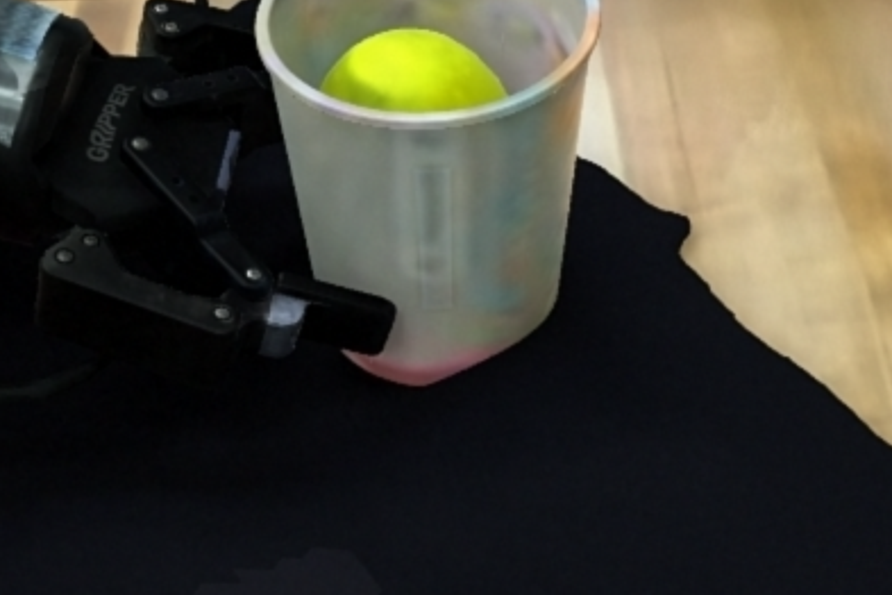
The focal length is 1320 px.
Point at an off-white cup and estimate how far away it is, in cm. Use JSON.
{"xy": [495, 230], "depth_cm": 38.1}
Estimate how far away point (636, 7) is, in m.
0.59
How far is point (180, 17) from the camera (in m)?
0.46
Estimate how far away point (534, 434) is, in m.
0.41
